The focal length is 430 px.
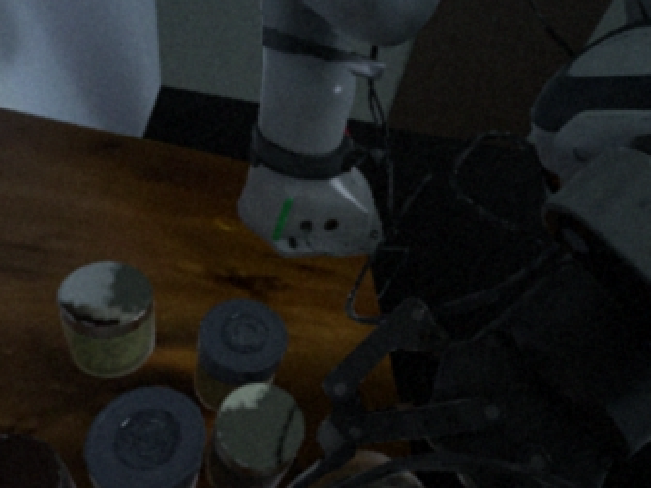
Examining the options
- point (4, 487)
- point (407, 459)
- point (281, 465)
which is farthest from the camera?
point (281, 465)

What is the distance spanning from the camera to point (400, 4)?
370 millimetres

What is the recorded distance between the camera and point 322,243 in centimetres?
62.0

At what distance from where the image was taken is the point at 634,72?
8.69 inches

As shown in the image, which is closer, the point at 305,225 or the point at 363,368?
the point at 363,368

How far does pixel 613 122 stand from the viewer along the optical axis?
0.513ft

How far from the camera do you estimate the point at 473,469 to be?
108 mm

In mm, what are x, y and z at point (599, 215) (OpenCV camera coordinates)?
(74, -7, 115)

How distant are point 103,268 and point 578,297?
1.238 feet

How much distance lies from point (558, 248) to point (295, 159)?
1.348 feet

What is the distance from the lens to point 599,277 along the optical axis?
0.132 meters

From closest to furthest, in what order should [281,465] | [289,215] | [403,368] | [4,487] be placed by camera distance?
[4,487]
[281,465]
[289,215]
[403,368]

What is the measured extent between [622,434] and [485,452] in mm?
50

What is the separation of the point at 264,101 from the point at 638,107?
15.42 inches

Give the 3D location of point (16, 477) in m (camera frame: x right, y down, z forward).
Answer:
(-0.190, 0.144, 0.249)

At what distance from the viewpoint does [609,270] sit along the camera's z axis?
0.123m

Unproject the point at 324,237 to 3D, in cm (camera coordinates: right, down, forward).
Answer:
(-0.1, -0.7, 62.3)

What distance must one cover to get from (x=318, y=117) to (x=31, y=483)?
1.383 ft

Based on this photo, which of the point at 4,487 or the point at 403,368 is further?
the point at 403,368

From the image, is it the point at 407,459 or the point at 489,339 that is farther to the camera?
the point at 489,339

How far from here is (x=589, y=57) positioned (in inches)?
10.11

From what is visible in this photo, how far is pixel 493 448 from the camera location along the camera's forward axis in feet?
0.556

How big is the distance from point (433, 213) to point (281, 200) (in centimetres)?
157.4
